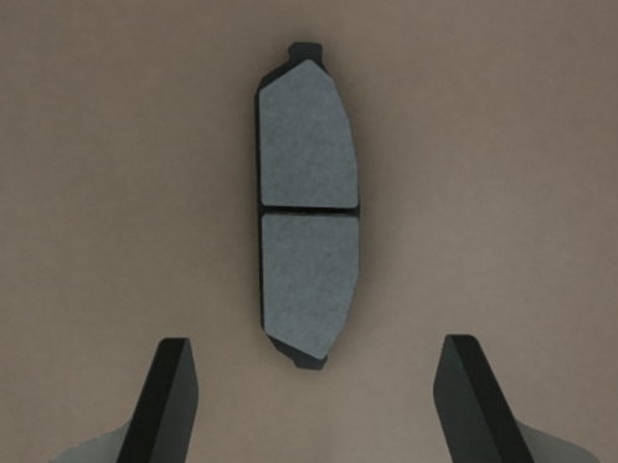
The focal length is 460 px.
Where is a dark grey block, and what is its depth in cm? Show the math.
Pixel: (303, 233)
Endpoints: (303, 42), (312, 369)
Size in the image = √((312 − 303)² + (369 − 42)²) = 327 px
Actual size ≈ 11.8 cm
Distance from the camera = focal length × actual size / size in the image = 460 × 11.8 / 327 = 16.6 cm
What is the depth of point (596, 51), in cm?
15.8
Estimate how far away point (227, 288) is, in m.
0.179
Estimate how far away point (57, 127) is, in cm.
16.8
